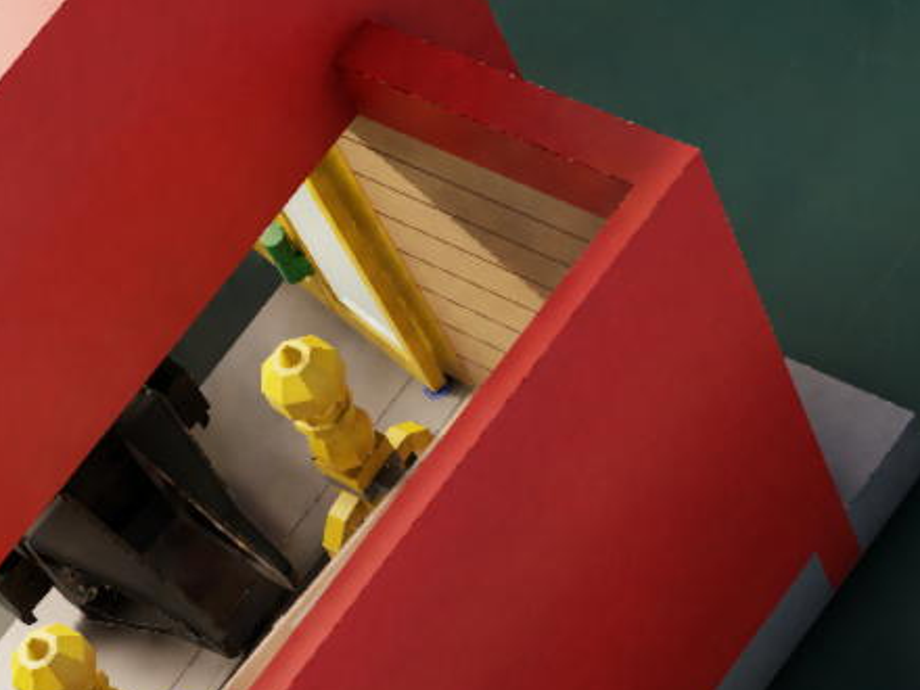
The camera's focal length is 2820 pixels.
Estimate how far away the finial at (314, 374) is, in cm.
92.9
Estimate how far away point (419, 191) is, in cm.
89.4
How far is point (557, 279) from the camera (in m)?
0.880
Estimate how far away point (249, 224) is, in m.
0.856
